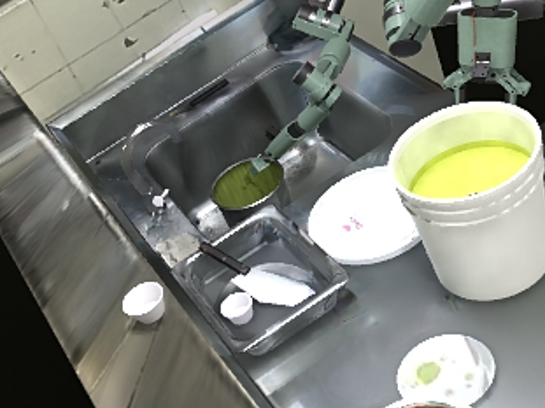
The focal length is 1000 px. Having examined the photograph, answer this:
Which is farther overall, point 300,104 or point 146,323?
point 300,104

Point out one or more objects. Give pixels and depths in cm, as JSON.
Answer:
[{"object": "silver sink tap spout", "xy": [165, 126], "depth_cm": 228.5}, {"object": "white bucket", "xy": [456, 240], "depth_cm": 171.0}, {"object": "knife", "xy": [260, 286], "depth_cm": 200.5}]

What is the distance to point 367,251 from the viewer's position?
199.4cm

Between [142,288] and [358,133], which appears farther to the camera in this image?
[358,133]

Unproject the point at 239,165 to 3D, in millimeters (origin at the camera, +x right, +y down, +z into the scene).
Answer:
(-85, -97, 2545)

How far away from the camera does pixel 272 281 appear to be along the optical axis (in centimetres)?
200.6

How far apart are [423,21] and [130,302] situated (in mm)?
746

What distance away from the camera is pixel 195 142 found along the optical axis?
2.64 m

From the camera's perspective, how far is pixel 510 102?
6.003ft

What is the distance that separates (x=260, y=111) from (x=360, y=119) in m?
0.31

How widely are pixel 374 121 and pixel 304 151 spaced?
1.280 feet

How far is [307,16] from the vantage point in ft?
8.18

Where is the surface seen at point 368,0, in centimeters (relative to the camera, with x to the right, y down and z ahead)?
(31.3, -66.1, 334.3)

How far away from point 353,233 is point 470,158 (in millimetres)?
317

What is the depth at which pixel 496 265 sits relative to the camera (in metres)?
1.74

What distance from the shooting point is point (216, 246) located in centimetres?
209.4

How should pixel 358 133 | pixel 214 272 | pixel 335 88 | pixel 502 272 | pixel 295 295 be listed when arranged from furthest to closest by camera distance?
pixel 358 133, pixel 335 88, pixel 214 272, pixel 295 295, pixel 502 272

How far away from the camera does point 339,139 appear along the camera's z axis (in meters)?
2.72
